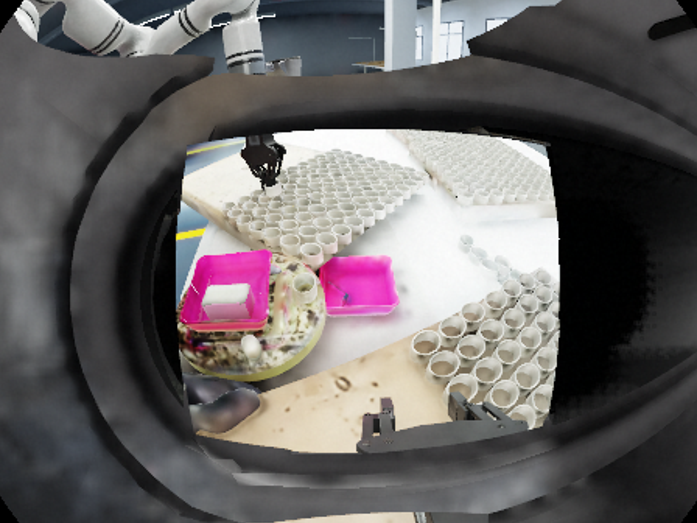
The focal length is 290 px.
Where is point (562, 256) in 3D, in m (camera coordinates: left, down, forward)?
(-0.013, 0.000, 0.015)

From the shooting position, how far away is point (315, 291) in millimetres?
332

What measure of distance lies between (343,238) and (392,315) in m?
0.138

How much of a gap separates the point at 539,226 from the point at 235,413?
0.653m

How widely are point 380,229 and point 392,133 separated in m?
0.547

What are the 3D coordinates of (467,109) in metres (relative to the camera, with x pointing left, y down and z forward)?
(-0.008, -0.010, 0.017)

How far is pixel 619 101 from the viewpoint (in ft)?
0.041

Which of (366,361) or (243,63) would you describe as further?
(243,63)

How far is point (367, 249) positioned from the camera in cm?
48.7

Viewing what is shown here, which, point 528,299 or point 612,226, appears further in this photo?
point 528,299

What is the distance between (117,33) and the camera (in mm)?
228

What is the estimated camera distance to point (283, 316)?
317 mm

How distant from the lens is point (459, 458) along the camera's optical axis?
1.5cm

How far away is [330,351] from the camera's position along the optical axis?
338 millimetres

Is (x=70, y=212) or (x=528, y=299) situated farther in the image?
(x=528, y=299)

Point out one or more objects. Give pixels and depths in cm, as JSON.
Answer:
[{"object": "ring", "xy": [455, 363], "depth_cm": 26.8}, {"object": "pink tray", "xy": [259, 271], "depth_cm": 36.1}, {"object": "rings", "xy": [315, 193], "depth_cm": 54.4}]

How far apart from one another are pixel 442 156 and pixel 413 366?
59.3 centimetres

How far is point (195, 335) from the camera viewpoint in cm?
29.4
